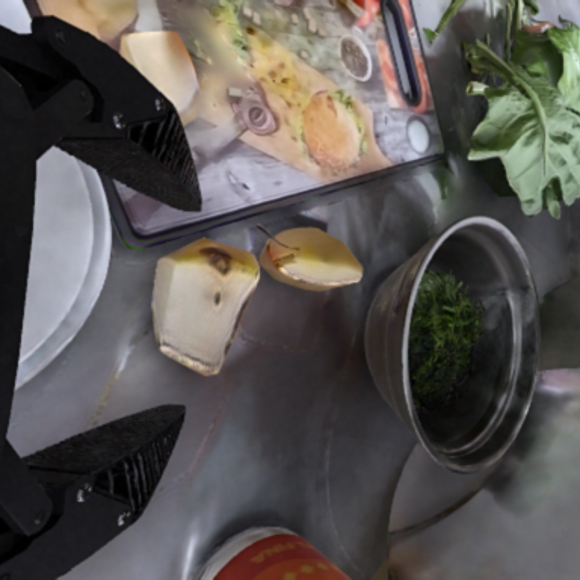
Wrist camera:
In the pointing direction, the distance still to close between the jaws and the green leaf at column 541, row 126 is 0.14 meters.
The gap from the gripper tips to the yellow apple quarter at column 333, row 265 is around 0.09 meters.
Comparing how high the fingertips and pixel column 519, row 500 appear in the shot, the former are higher.
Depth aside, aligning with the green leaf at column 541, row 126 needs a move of 0.23 meters to the right and 0.16 meters up.
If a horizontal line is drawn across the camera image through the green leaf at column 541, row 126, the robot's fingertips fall below it.
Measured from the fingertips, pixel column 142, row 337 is 0.04 meters away.
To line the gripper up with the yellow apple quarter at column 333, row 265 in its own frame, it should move 0.06 meters to the right and 0.03 meters up.
